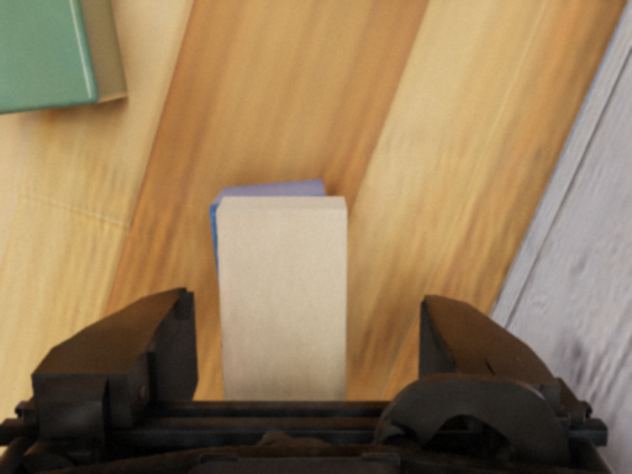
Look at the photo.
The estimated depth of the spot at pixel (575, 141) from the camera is 19 cm.
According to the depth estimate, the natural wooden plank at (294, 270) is 15 cm from the camera.
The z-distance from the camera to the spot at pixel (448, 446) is 11 cm.
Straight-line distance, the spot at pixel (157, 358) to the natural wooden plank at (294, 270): 4 cm.
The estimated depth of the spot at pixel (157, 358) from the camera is 12 cm.
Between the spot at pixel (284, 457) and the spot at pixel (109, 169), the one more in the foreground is the spot at pixel (284, 457).
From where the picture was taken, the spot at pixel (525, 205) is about 20 cm away.
